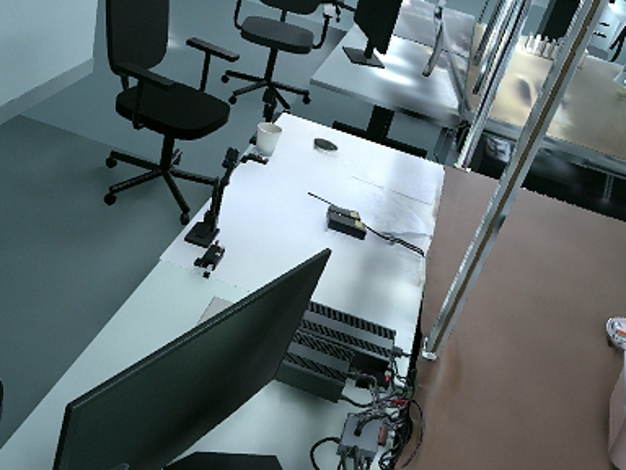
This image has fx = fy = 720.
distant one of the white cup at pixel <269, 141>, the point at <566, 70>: the white cup at pixel <269, 141>
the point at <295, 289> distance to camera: 118 cm
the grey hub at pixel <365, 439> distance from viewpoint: 148 cm
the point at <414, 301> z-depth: 202 cm
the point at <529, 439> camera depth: 164 cm
